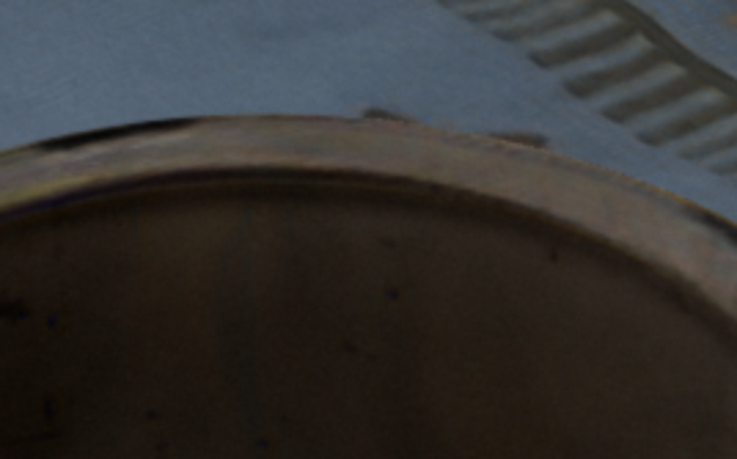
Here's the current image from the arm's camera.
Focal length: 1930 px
Input: Can you tell if the spot at pixel [611, 435] is more than 270 mm away from the camera? (yes/no)
Output: No.
Input: From this vantage point, how far off is the spot at pixel [268, 402]? Tell me briefly.
Output: It's 167 mm away.
Input: Give the depth of the spot at pixel [331, 237] relative to the camera. Tell me briefly.
Output: I'd say 156 mm.
Input: does the spot at pixel [295, 441] sit further than 250 mm away from the lens
(yes/no)
Output: No.
Input: Camera-to-spot at pixel [130, 199] range? Tell me briefly.
Output: Roughly 153 mm.
Input: How far does the camera sit from the spot at pixel [281, 361]? Tell me briefly.
Output: 164 mm.
